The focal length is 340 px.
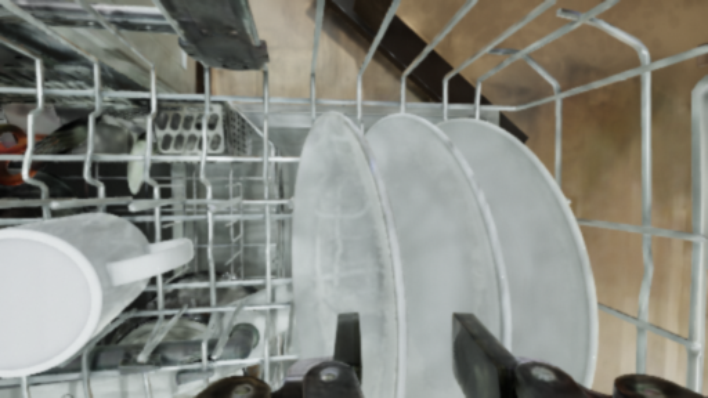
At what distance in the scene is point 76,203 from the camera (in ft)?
0.680

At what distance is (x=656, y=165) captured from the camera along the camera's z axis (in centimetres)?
100.9

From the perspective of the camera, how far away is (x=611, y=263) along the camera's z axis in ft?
3.299

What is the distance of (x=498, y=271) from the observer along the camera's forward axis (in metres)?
0.127

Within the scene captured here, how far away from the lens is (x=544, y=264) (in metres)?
0.163

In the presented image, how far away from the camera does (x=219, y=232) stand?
694 mm

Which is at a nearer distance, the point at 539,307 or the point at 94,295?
the point at 539,307

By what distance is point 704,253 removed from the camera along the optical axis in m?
0.184

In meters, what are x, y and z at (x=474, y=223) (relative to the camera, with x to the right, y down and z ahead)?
(0.052, 0.010, 0.147)

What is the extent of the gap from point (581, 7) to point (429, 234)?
3.665ft

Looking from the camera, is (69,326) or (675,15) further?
(675,15)

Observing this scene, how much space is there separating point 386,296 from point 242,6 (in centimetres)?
16.8

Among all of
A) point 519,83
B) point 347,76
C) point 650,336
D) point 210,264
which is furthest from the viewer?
point 650,336

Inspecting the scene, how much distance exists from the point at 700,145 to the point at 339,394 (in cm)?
22.9

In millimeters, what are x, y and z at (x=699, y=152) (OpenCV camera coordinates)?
(184, -25, 182)

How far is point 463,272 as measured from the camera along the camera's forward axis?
16.4 centimetres

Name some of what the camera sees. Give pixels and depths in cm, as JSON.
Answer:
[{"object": "white cup", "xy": [87, 256], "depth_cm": 19.4}, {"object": "dishwasher rack", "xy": [230, 33], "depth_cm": 22.1}]

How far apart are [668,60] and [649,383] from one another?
20.4cm
